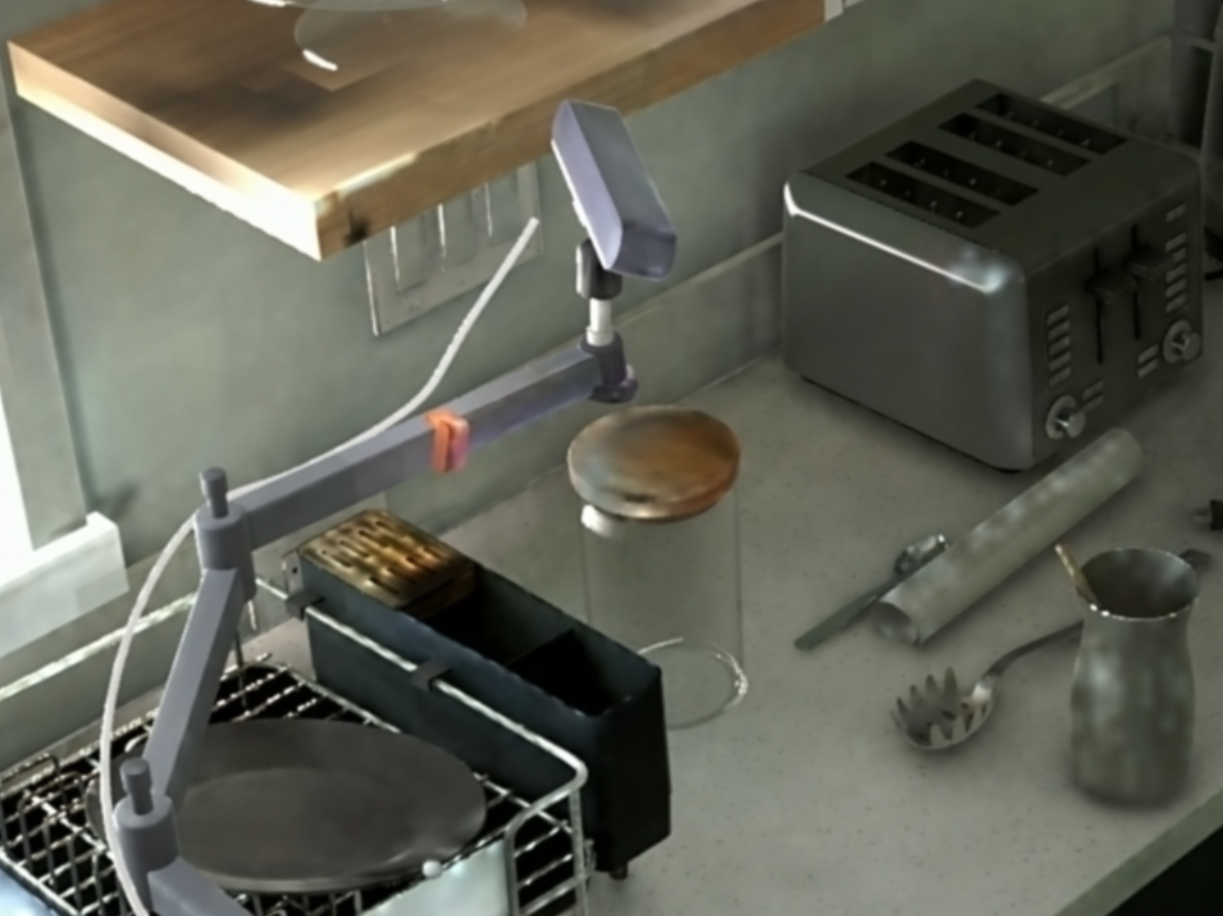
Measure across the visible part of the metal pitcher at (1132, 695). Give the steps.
Physical size ~ 17.5 cm
Edge pixels: (1129, 804), (1137, 547)
Size in pixels = sqrt((1137 - 1129)**2 + (804 - 547)**2) = 257 px
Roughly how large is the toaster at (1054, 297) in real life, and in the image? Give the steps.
Physical size ~ 36.5 cm
Edge pixels: (784, 199), (1202, 352)
Size in pixels = sqrt((1202 - 784)**2 + (352 - 199)**2) = 445 px
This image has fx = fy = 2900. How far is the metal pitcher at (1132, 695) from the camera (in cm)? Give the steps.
Distance = focal length * physical size / size in pixels = 2900 * 17.5 / 257 = 197.5 cm
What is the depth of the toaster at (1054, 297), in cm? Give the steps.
Distance = focal length * physical size / size in pixels = 2900 * 36.5 / 445 = 237.9 cm
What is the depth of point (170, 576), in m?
2.109
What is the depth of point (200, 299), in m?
2.049
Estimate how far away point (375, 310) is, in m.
2.166
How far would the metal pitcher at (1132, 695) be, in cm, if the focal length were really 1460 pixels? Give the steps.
Distance = focal length * physical size / size in pixels = 1460 * 17.5 / 257 = 99.4 cm
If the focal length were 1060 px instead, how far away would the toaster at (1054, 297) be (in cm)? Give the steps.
Distance = focal length * physical size / size in pixels = 1060 * 36.5 / 445 = 86.9 cm
